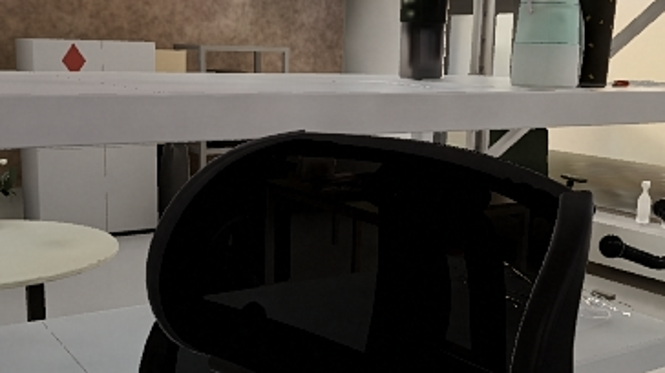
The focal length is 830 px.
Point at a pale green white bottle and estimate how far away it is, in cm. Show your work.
Pixel: (543, 17)
Endpoints: (519, 12), (582, 17)
Apparent span = sqrt((582 - 519)^2 + (17 - 12)^2) = 63 px
Actual span ≈ 9.5 cm
Distance from the camera = focal length * actual span / apparent span = 830 * 9.5 / 63 = 125.2 cm
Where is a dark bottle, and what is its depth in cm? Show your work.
Pixel: (428, 33)
Endpoints: (400, 19), (447, 20)
Apparent span = sqrt((447 - 400)^2 + (20 - 19)^2) = 47 px
Actual span ≈ 8.4 cm
Distance from the camera = focal length * actual span / apparent span = 830 * 8.4 / 47 = 148.3 cm
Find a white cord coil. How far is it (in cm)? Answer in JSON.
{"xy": [592, 309], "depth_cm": 150.7}
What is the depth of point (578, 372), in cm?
131.5
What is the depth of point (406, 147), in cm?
50.7
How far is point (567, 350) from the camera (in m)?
0.330
